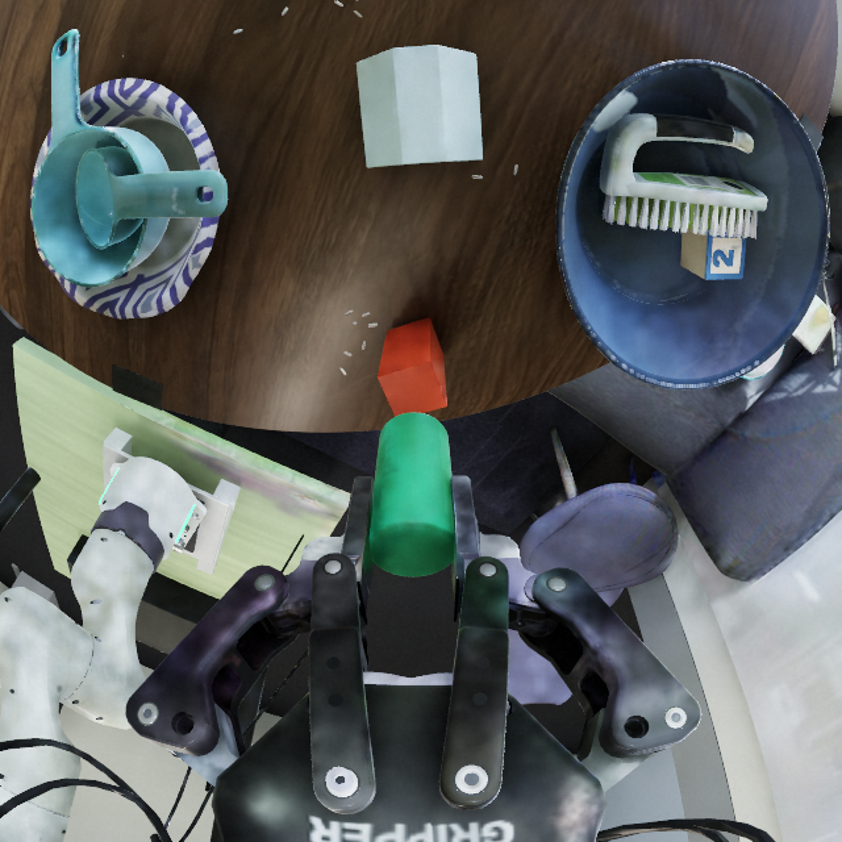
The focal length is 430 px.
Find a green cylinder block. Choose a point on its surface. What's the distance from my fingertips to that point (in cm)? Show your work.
Where the fingertips would meet: at (413, 496), depth ≈ 15.5 cm
Green cylinder block: at (407, 470), depth ≈ 14.4 cm
Forward = object depth - fingertip depth = 14.4 - 15.5 = -1.1 cm
Right of the fingertips ≈ -0.2 cm
Down from the fingertips ≈ -1.1 cm
Total distance = √(forward² + right² + down²) = √((-1.1)² + (-0.2)² + (-1.1)²) = 1.6 cm
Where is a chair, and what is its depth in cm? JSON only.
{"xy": [633, 537], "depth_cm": 135.1}
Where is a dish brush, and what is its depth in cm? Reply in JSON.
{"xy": [663, 199], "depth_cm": 18.2}
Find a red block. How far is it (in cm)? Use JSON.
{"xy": [407, 379], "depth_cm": 21.7}
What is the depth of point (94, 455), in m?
0.670
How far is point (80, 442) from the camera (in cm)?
65.2
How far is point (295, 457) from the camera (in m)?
1.739
